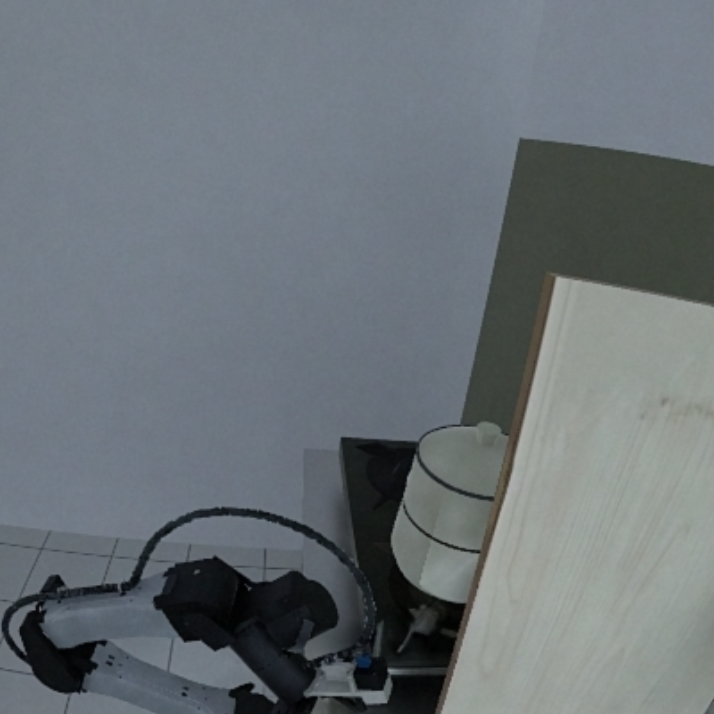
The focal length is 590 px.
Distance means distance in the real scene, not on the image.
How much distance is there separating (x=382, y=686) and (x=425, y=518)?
355mm

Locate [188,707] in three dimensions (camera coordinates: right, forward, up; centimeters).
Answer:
(-22.2, 62.7, -43.0)

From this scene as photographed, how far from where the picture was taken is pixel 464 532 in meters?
0.846

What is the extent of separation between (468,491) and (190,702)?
19.28 inches

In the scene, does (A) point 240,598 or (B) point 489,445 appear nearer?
(A) point 240,598

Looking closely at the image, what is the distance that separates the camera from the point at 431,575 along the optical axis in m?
0.885

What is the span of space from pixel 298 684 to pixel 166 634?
15.3cm

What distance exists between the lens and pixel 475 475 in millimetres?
854

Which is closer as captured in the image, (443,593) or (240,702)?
(240,702)

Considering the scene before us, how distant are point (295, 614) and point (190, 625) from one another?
0.110 meters

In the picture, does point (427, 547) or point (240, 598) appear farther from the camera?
point (427, 547)

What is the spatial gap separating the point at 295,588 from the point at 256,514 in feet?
0.295

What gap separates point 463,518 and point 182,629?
45.3 cm

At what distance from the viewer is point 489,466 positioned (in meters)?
0.865

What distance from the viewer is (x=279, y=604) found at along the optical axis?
1.808 feet

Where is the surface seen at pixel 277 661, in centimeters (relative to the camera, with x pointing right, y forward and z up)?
(-9.2, 57.2, -32.3)

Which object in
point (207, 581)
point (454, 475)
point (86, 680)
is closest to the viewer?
point (207, 581)

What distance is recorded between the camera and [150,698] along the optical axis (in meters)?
0.621

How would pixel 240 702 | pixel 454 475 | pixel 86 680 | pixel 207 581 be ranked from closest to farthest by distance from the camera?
pixel 207 581 → pixel 86 680 → pixel 240 702 → pixel 454 475

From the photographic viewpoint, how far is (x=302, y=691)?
1.878 feet

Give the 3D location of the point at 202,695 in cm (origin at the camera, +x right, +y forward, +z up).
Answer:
(-20.7, 64.9, -42.3)

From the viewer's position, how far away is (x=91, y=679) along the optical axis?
1.976 ft

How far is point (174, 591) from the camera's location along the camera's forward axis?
0.556 meters
